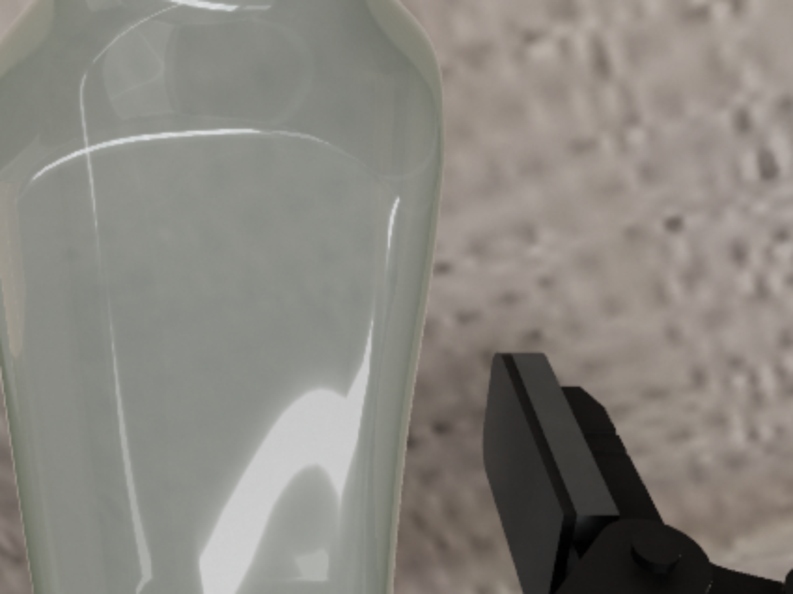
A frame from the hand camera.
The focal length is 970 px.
Operator: Am I, at my fingertips, closer than 20 centimeters to the surface at (12, 585)?
Robot: yes
